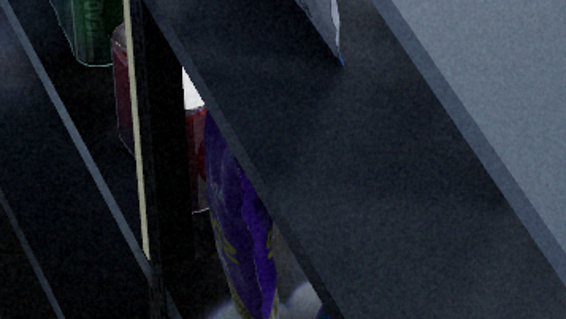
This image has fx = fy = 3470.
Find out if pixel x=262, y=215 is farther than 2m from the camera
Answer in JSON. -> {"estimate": true}
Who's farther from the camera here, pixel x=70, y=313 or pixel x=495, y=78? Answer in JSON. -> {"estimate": "pixel x=70, y=313"}
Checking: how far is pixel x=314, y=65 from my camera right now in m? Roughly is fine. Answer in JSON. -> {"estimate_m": 3.1}
